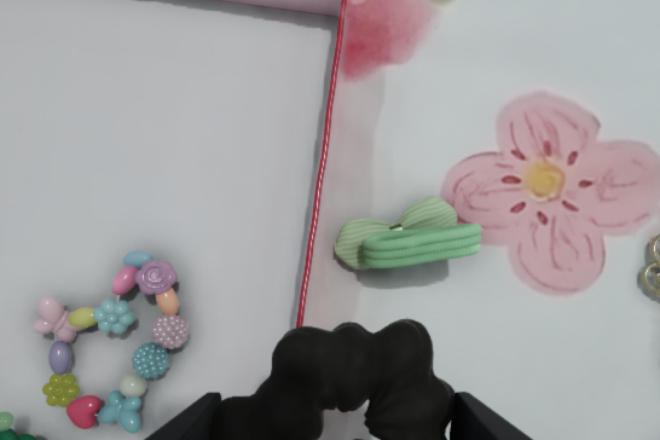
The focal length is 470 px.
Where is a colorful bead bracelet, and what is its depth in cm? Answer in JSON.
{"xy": [154, 277], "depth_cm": 17.2}
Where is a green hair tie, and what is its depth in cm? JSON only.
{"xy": [354, 245], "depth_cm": 18.0}
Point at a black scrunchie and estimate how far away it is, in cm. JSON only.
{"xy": [423, 401], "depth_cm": 10.1}
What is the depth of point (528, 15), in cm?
19.5
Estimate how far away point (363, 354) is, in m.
0.10
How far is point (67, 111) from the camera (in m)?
0.19
